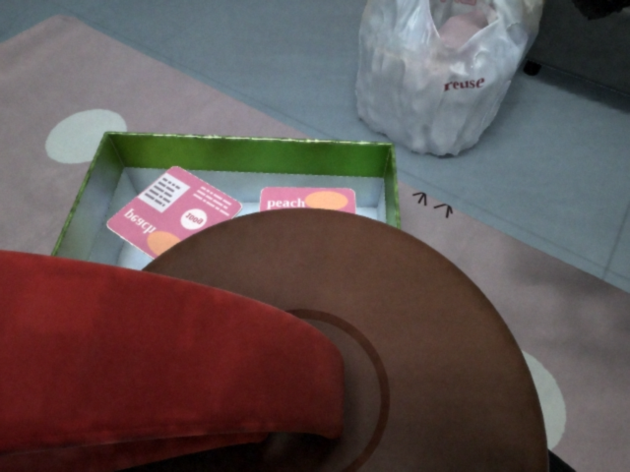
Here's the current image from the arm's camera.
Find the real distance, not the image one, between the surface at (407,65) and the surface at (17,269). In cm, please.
It comes to 91.8 centimetres.
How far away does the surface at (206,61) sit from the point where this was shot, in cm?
Looks like 119.3 centimetres.
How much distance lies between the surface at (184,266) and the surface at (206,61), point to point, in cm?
125.2 centimetres or so.
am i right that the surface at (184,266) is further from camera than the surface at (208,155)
No
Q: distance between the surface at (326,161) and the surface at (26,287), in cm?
Close to 30.9 centimetres.
